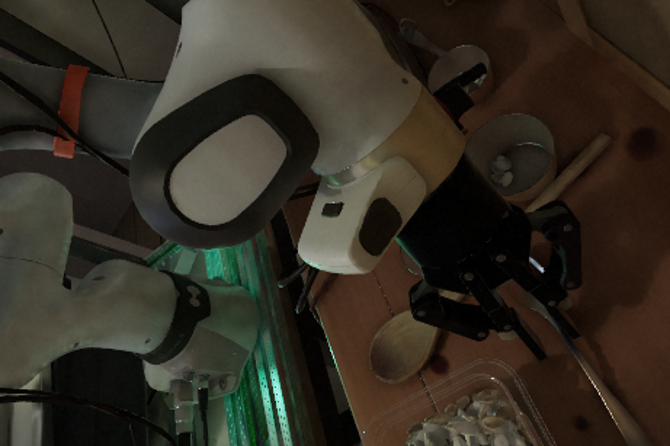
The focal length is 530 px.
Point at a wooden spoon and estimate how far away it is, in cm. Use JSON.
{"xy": [404, 358], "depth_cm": 50.4}
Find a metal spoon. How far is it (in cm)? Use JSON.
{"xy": [622, 422], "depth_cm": 38.0}
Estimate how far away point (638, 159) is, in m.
0.45
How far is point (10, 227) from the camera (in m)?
0.57
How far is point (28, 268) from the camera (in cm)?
56.7
